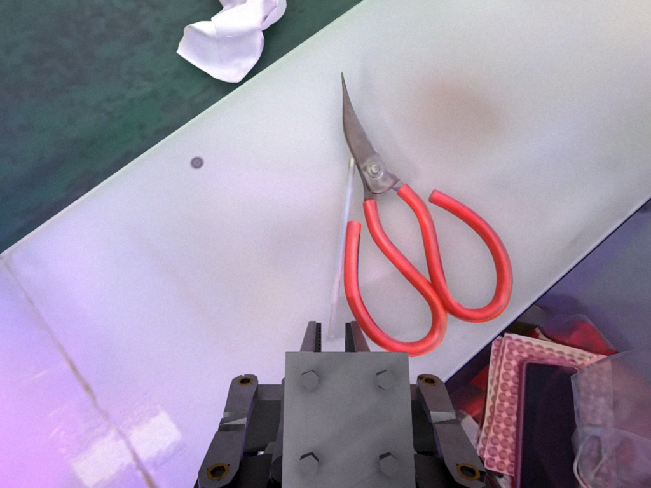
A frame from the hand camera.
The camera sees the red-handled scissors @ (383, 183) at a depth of 23 cm.
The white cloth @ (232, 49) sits 30 cm from the camera.
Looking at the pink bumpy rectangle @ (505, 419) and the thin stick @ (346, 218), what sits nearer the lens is the thin stick.
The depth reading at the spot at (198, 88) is 30 cm.
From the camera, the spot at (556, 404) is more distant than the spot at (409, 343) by 25 cm.
